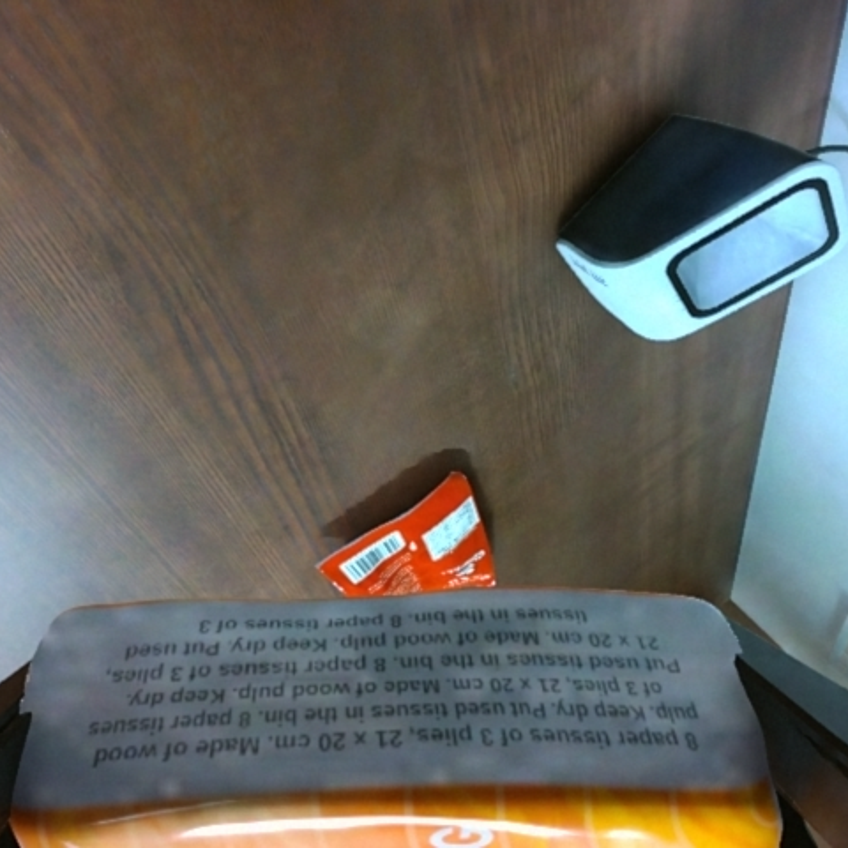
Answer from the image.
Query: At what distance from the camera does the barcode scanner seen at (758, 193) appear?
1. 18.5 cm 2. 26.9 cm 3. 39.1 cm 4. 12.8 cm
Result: 3. 39.1 cm
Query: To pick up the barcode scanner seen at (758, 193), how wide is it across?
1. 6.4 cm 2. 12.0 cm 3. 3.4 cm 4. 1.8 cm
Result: 2. 12.0 cm
